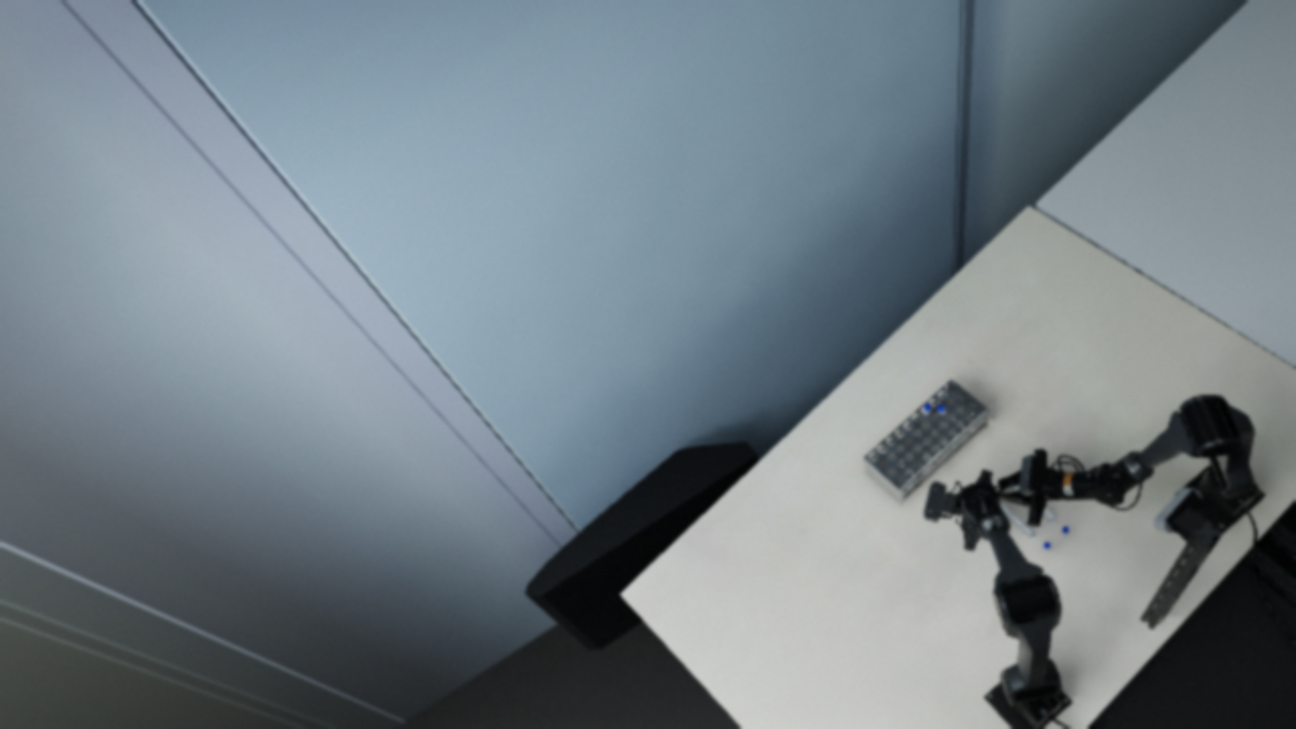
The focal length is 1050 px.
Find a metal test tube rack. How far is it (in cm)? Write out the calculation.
Location: (912, 474)
Endpoints: (879, 483), (975, 396)
Span in pixels = √((975 − 879)² + (483 − 396)²) = 130 px
Actual span ≈ 28.7 cm
Distance = focal length × actual span ÷ span in pixels = 1050 × 28.7 ÷ 130 = 231.8 cm
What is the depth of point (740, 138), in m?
2.131
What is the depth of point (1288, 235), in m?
2.401
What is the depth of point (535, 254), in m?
1.954
